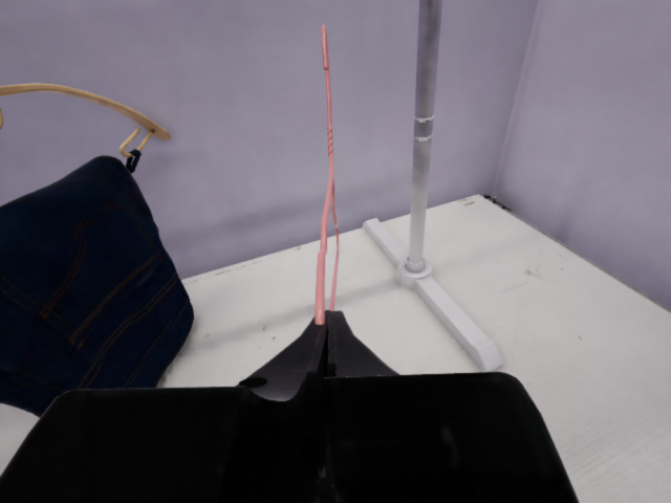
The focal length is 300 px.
The Euclidean distance from the gripper fingertips to the beige hanger @ (100,100) is 15.8 inches.
The fingertips would draw even with the clothes rack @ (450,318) after a forward move of 6.0 inches.
The lateral move that lines the hand up with the clothes rack is 6.7 inches to the right.
